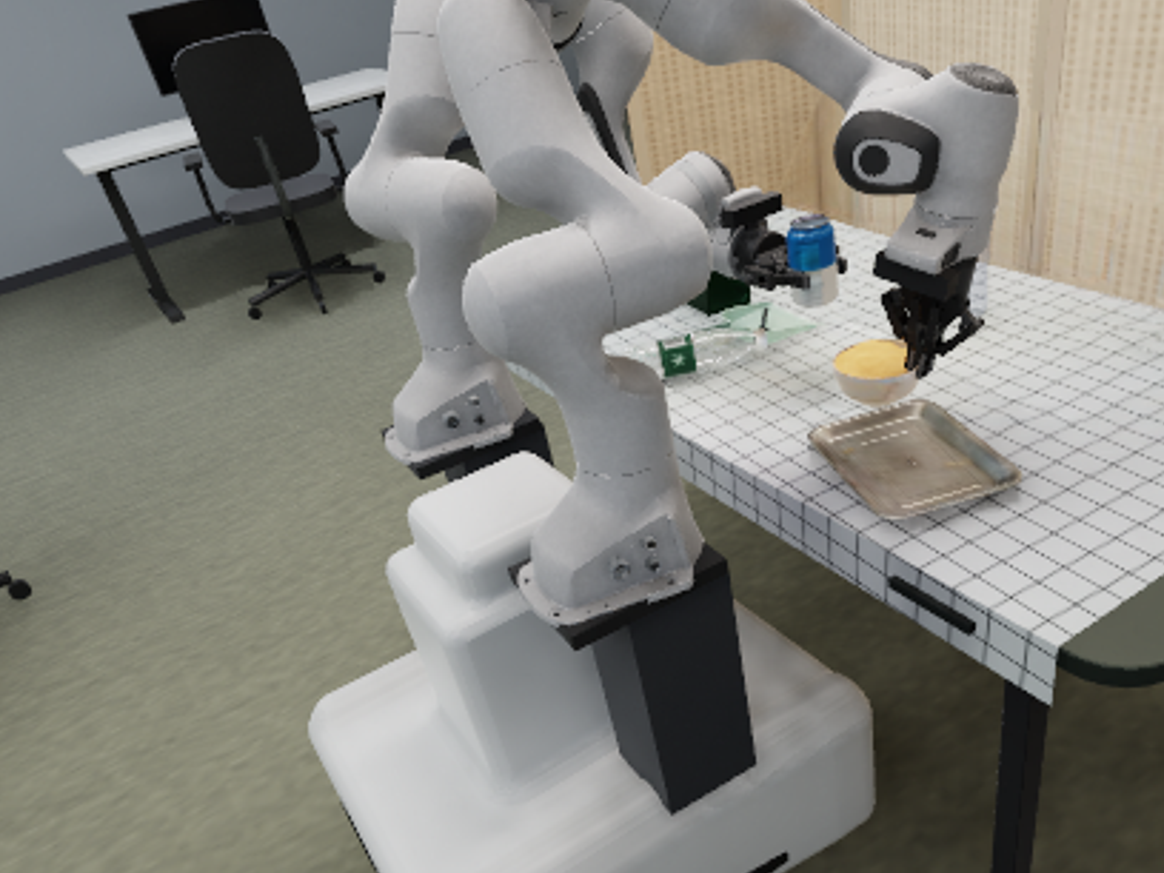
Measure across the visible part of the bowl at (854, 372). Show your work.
Real span ≈ 10.1 cm
Edges: (833, 373), (915, 373)
Apparent span = 915 − 833 = 82 px
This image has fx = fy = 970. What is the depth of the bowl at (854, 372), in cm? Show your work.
Depth = focal length × real span ÷ apparent span = 970 × 10.1 ÷ 82 = 119.5 cm
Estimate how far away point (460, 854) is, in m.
1.30
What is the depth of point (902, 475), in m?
1.21
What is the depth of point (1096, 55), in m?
1.59
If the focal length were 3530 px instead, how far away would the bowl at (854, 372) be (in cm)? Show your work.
Depth = focal length × real span ÷ apparent span = 3530 × 10.1 ÷ 82 = 434.8 cm
